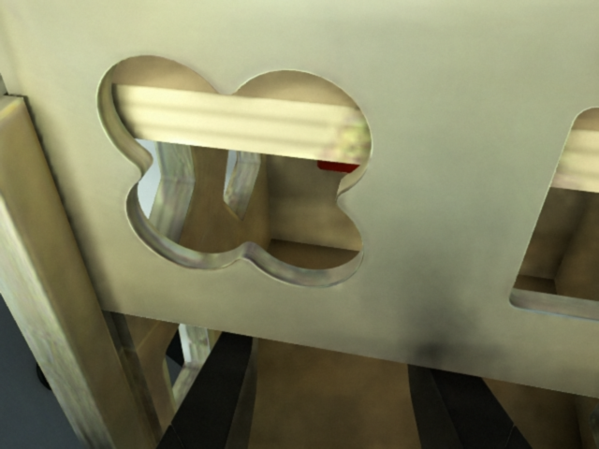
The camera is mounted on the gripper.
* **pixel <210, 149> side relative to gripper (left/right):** left
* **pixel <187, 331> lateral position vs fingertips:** 4 cm to the left
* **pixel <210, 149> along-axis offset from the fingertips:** 5 cm
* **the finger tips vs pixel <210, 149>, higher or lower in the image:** lower
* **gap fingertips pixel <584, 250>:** 11 cm
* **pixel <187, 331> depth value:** 18 cm
